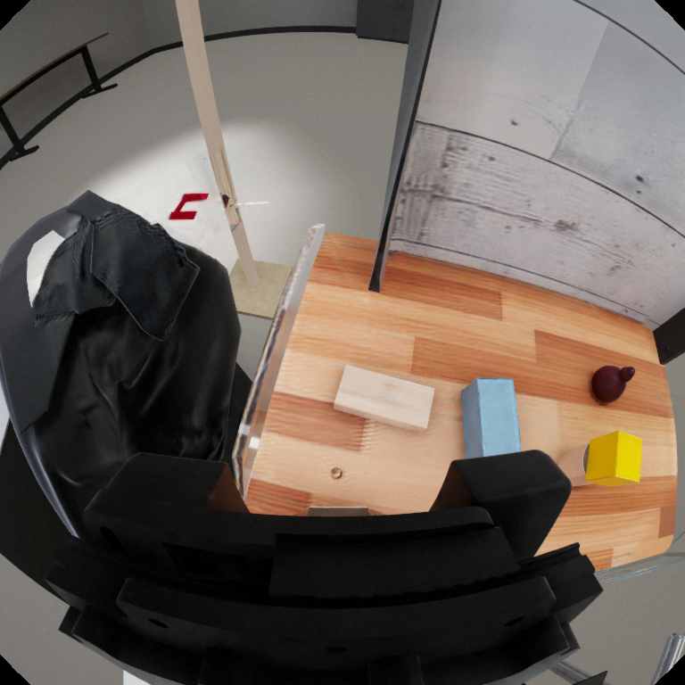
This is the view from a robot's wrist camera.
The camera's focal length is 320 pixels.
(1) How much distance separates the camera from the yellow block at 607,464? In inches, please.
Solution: 5.5 inches
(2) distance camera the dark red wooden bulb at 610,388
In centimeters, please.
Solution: 19.2 centimeters
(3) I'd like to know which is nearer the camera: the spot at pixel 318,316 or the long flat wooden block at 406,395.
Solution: The long flat wooden block at 406,395
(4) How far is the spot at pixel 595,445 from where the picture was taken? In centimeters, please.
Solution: 15.8 centimeters
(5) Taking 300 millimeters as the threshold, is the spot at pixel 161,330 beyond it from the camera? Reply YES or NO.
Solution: NO
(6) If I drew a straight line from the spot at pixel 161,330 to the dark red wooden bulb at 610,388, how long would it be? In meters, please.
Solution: 0.358 meters
